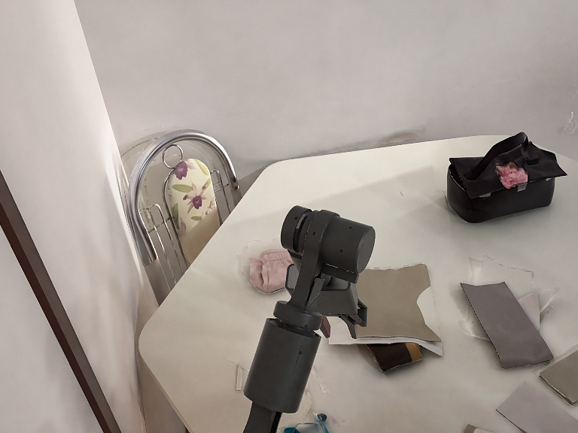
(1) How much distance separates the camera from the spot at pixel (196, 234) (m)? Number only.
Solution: 1.57
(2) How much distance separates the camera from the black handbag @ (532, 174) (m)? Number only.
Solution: 1.35
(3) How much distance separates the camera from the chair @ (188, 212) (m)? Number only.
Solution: 1.53
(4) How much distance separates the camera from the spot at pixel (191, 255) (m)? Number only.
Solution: 1.57
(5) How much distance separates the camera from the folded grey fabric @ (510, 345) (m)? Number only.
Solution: 1.10
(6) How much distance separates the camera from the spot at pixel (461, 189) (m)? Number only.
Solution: 1.36
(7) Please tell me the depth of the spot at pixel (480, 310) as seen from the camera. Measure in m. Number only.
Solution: 1.17
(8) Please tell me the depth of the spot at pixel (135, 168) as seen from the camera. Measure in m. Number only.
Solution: 1.41
